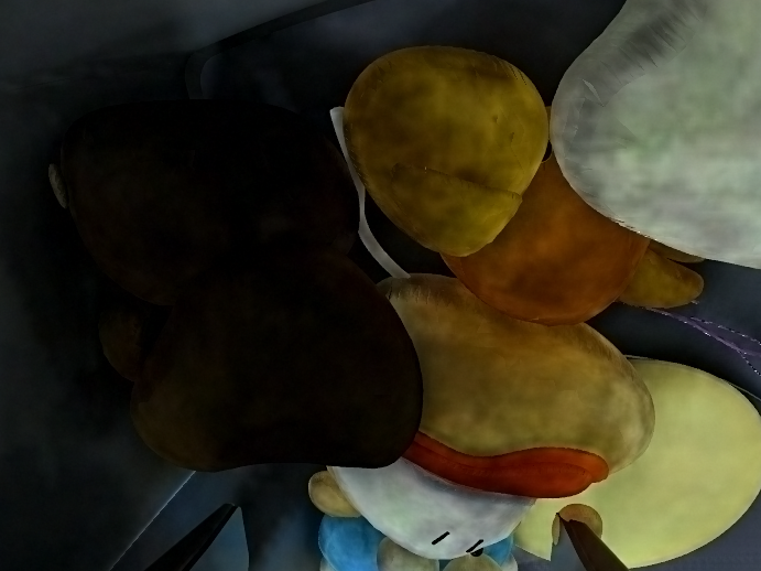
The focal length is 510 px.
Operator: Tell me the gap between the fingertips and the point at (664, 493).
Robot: 6.8 cm
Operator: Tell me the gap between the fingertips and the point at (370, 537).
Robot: 3.4 cm
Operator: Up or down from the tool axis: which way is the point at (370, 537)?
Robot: down
